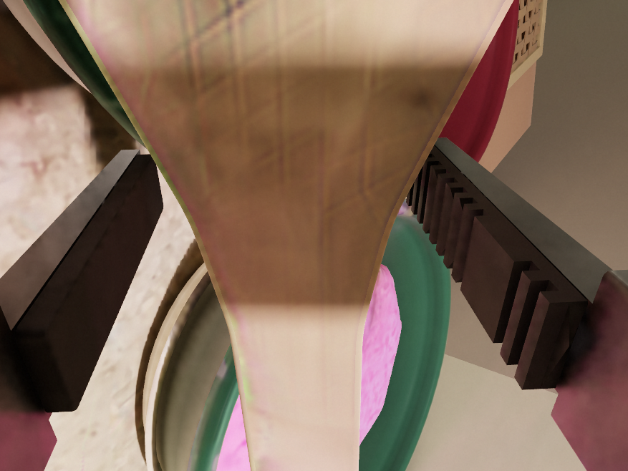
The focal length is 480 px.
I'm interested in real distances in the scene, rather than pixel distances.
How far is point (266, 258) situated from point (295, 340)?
0.02 m

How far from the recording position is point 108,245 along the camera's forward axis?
6.3 cm

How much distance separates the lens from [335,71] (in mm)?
76

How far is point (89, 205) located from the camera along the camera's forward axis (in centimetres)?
6.9

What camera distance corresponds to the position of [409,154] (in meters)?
0.08

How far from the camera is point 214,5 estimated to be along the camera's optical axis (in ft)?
0.24

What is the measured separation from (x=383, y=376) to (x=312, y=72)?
0.49 meters

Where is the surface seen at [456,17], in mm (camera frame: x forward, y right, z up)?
(74, 21, 32)

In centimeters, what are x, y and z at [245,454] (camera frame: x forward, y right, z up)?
(34.7, -5.1, -16.5)

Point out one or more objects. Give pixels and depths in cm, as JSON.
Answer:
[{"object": "cream curved band", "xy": [163, 345], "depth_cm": 35.7}]

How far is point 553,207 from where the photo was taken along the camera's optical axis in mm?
983

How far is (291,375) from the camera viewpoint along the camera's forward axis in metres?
0.10

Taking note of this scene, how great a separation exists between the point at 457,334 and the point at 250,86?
72.8 cm

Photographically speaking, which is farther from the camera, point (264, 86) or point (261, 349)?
point (261, 349)

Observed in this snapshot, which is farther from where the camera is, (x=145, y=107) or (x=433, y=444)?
(x=433, y=444)

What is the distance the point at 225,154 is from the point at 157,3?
24 mm

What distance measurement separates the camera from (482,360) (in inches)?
27.33

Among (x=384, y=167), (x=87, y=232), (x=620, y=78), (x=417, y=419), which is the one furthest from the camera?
(x=620, y=78)
